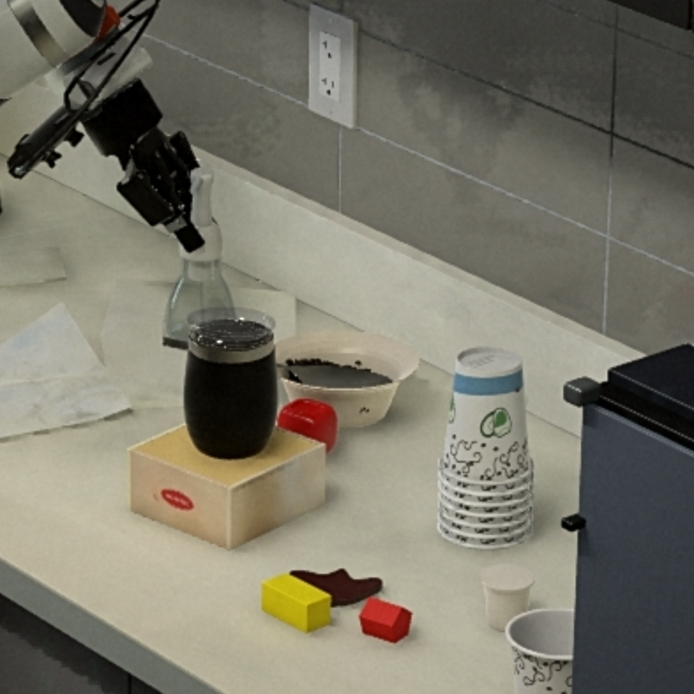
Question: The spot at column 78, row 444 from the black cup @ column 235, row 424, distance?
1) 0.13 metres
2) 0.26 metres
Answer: 2) 0.26 metres

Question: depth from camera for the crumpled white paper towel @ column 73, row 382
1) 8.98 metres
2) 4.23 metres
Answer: 2) 4.23 metres

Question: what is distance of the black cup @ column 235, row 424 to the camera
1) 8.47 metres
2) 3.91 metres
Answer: 2) 3.91 metres

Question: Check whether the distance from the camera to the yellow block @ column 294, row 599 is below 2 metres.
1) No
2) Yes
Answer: 1) No

